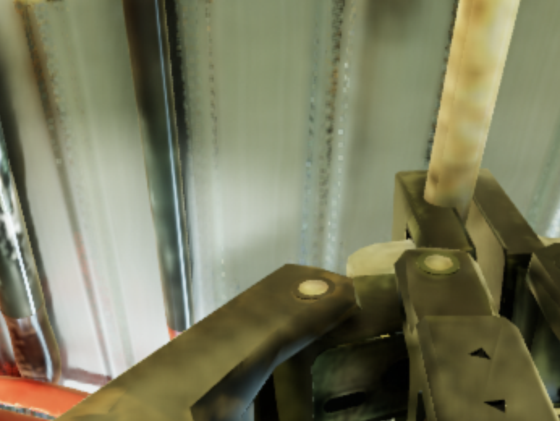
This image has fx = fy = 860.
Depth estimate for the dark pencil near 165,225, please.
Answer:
It's about 20 centimetres away.
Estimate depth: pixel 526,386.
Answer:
That's 9 centimetres.
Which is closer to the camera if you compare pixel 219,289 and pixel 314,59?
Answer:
Closer: pixel 314,59
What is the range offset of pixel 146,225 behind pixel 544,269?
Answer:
by 9 centimetres
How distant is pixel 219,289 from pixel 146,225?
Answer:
Somewhere around 3 centimetres.
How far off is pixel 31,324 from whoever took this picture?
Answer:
It's about 22 centimetres away.
